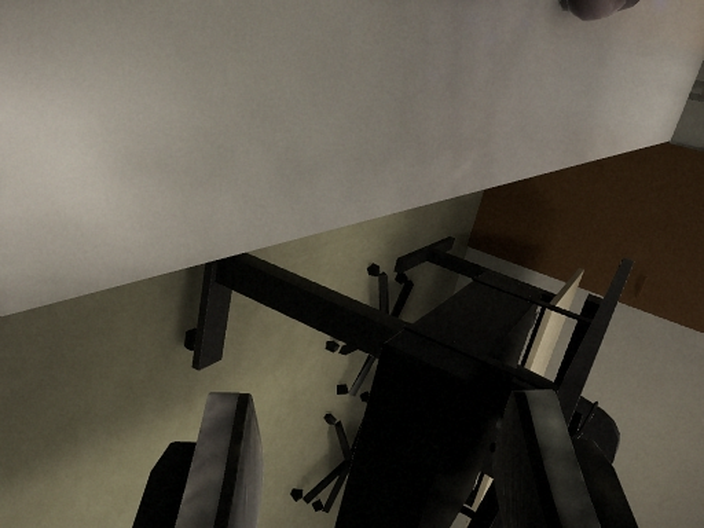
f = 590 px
Seen from the camera, the surface at (382, 140) lies at a depth of 3.3 in.
Seen from the camera, the surface at (598, 66) lies at a depth of 8.2 in.
Seen from the camera, the surface at (653, 17) lies at a depth of 11.5 in.
Seen from the camera, the surface at (202, 135) lies at a depth of 2.0 in.
Seen from the camera, the surface at (495, 37) lies at a depth of 4.2 in.
Seen from the camera, the surface at (235, 381) lies at a depth of 74.0 in.
